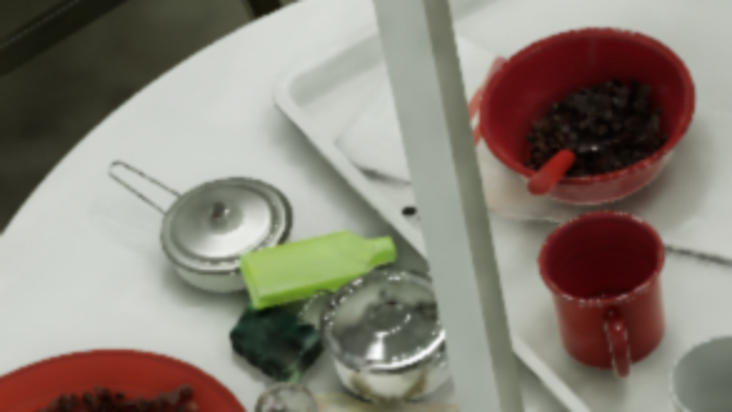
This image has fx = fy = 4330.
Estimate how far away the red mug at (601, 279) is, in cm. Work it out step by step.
True size: about 11.4 cm
Edge pixels: (599, 212), (604, 368)
Apparent size = sqrt((604 - 599)^2 + (368 - 212)^2) = 156 px
Depth = focal length * true size / apparent size = 4330 * 11.4 / 156 = 316.4 cm
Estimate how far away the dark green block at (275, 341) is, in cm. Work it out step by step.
True size: about 6.7 cm
Edge pixels: (239, 319), (312, 364)
Apparent size = sqrt((312 - 239)^2 + (364 - 319)^2) = 86 px
Depth = focal length * true size / apparent size = 4330 * 6.7 / 86 = 337.3 cm
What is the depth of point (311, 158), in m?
3.336
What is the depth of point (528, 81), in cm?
331.4
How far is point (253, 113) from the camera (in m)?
3.377
